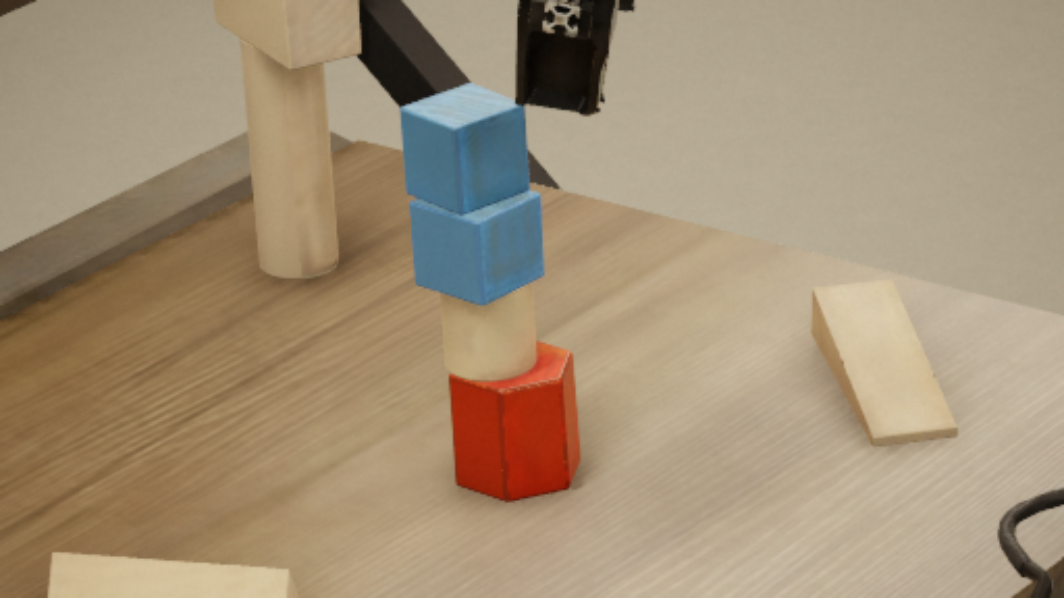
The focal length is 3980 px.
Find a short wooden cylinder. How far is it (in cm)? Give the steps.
Location: (468, 356)
Opposite edges: (443, 336), (535, 330)
Size in the image = sqrt((535 - 443)**2 + (336 - 330)**2) = 92 px
Physical size ~ 3.0 cm
Depth = focal length * physical size / size in the image = 3980 * 3.0 / 92 = 129.8 cm
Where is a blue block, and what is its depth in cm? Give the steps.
Location: (487, 239)
Opposite edges: (413, 255), (542, 245)
Size in the image = sqrt((542 - 413)**2 + (255 - 245)**2) = 129 px
Physical size ~ 4.1 cm
Depth = focal length * physical size / size in the image = 3980 * 4.1 / 129 = 126.5 cm
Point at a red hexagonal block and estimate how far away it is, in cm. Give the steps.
Location: (518, 459)
Opposite edges: (453, 426), (577, 417)
Size in the image = sqrt((577 - 453)**2 + (426 - 417)**2) = 124 px
Physical size ~ 4.1 cm
Depth = focal length * physical size / size in the image = 3980 * 4.1 / 124 = 131.6 cm
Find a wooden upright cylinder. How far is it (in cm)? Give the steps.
Location: (298, 212)
Opposite edges: (249, 160), (330, 153)
Size in the image = sqrt((330 - 249)**2 + (160 - 153)**2) = 81 px
Physical size ~ 2.9 cm
Depth = focal length * physical size / size in the image = 3980 * 2.9 / 81 = 142.5 cm
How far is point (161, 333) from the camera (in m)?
1.417
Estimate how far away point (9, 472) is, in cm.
132.1
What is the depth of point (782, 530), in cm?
125.5
